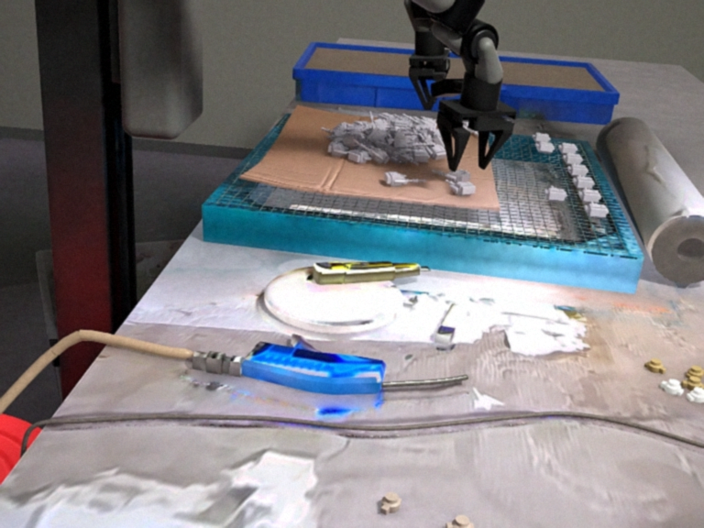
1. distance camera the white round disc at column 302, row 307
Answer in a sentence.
I'd say 1.11 m.
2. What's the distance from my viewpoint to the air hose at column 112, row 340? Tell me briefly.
Roughly 1.01 m from the viewpoint.
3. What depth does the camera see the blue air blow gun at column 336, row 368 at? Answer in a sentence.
The camera is 0.96 m from the blue air blow gun at column 336, row 368.
